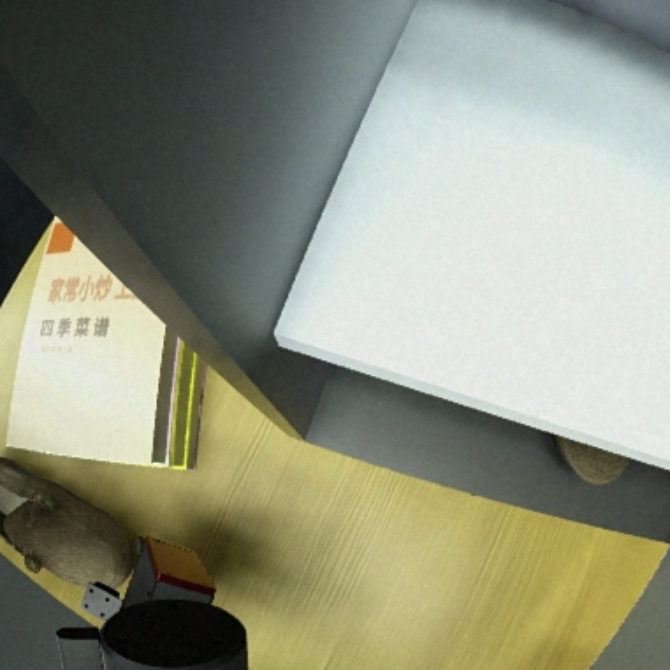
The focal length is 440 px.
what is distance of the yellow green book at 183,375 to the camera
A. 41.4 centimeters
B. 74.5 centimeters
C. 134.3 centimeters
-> A.
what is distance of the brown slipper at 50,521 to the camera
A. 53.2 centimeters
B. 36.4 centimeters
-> B.
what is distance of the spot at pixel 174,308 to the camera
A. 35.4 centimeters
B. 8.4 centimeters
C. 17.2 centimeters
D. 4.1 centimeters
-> B.
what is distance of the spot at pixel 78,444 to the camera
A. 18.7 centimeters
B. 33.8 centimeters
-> B.
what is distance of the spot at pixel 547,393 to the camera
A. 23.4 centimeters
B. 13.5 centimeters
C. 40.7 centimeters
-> B.
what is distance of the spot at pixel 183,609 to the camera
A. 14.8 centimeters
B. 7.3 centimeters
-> A.
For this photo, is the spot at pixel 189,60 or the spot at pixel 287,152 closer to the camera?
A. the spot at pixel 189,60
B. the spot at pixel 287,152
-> A.
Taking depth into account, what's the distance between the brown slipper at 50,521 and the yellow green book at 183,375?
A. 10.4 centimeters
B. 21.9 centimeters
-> B.
